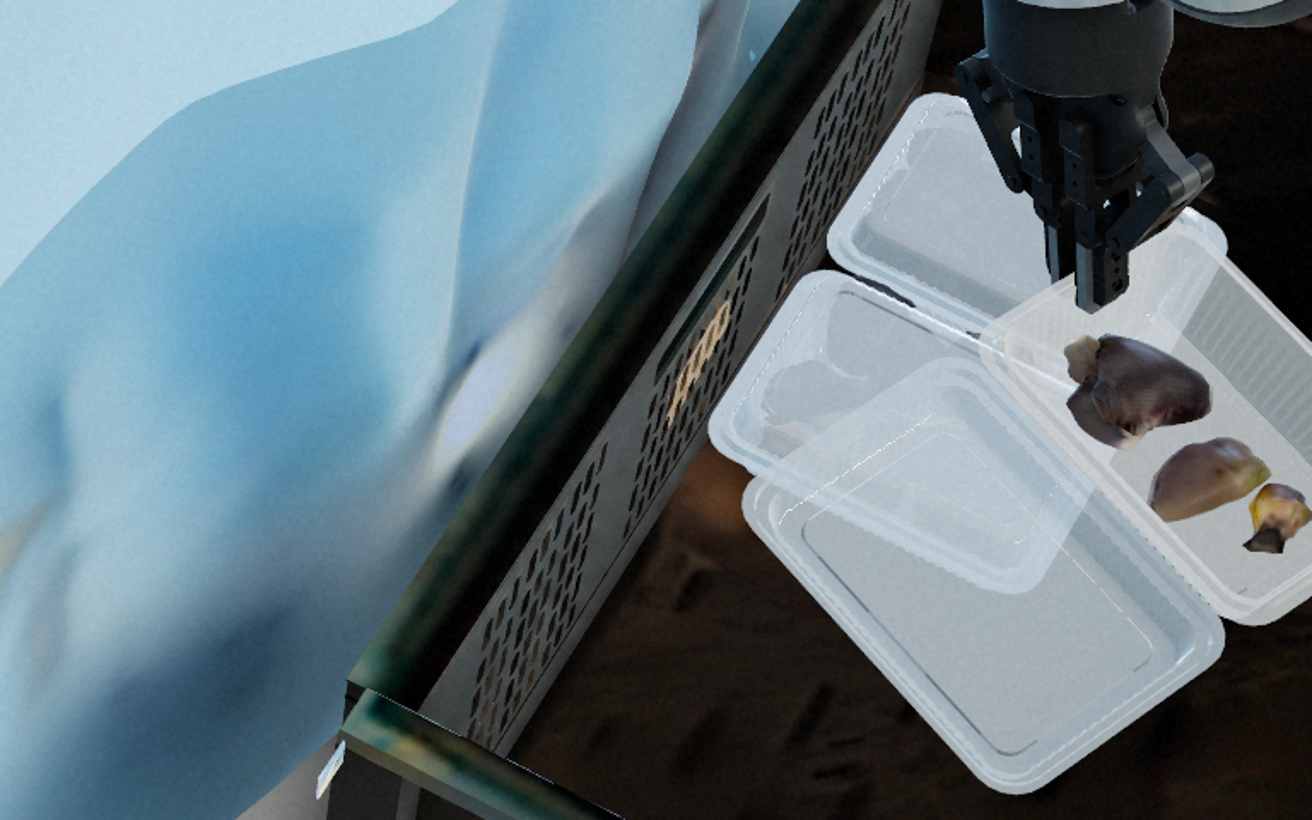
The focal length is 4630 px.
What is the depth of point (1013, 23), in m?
1.812
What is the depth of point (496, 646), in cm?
196.3
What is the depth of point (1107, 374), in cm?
191.5
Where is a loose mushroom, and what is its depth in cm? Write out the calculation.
Position in the image: (1124, 398)
Endpoints: (1069, 395), (1211, 385)
Apparent size = √((1211 − 1069)² + (395 − 385)²) = 142 px
Physical size ≈ 6.0 cm
Depth = focal length × physical size ÷ apparent size = 4630 × 6.0 ÷ 142 = 195.6 cm
